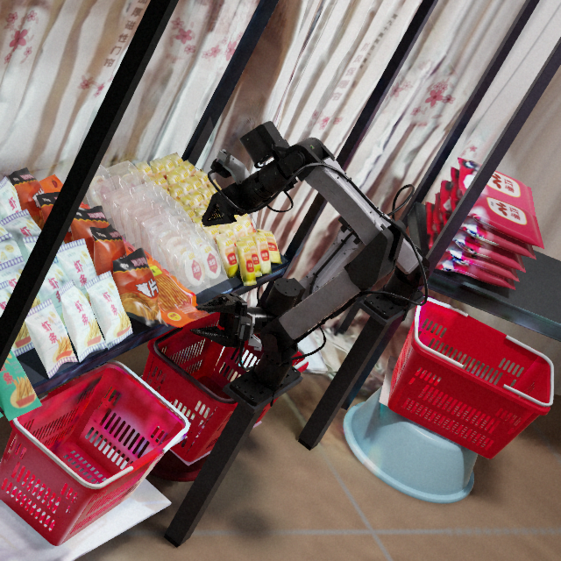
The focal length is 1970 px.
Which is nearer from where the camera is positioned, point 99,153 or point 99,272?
point 99,153

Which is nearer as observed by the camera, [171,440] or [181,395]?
[171,440]

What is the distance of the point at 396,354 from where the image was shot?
528.8 centimetres

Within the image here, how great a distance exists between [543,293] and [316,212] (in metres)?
0.783

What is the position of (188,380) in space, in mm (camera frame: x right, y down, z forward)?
(-195, 214, 4195)

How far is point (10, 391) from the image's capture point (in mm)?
3579

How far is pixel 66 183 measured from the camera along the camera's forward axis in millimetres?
3244

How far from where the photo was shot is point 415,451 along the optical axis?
4.752m

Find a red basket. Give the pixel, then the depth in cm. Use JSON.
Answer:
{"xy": [38, 465], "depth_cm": 377.4}

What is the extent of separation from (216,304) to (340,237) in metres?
0.302

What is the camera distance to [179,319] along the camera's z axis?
13.348 feet

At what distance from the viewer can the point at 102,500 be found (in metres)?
3.850

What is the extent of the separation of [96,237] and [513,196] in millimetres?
1317

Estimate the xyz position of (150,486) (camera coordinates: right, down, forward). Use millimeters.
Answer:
(-274, 432, 4136)

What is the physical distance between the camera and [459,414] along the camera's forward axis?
487.4 cm

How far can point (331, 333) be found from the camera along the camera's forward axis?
5.226 meters

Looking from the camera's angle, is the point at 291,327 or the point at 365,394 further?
the point at 365,394

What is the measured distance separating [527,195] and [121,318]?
1.413 metres
